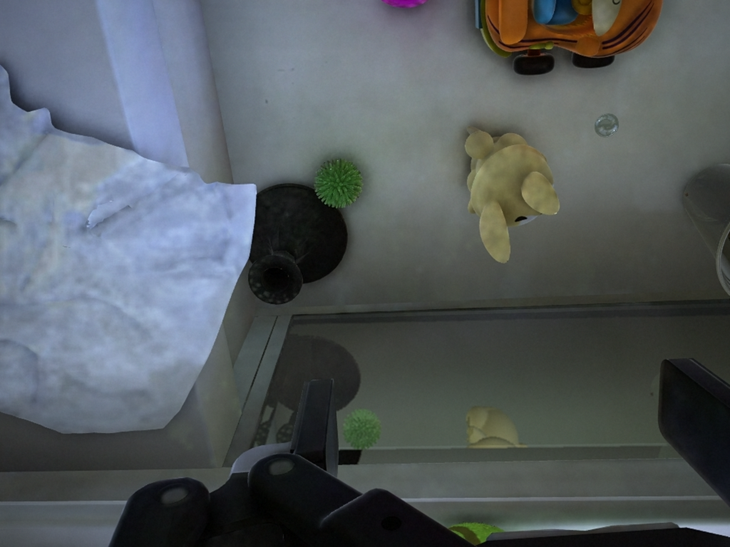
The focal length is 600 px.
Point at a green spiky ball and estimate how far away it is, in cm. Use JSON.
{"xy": [337, 190], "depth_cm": 47.6}
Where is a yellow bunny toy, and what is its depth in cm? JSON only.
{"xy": [521, 177], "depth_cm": 39.9}
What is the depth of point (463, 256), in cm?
53.0
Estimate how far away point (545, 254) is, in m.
0.525
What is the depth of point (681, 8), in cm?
43.4
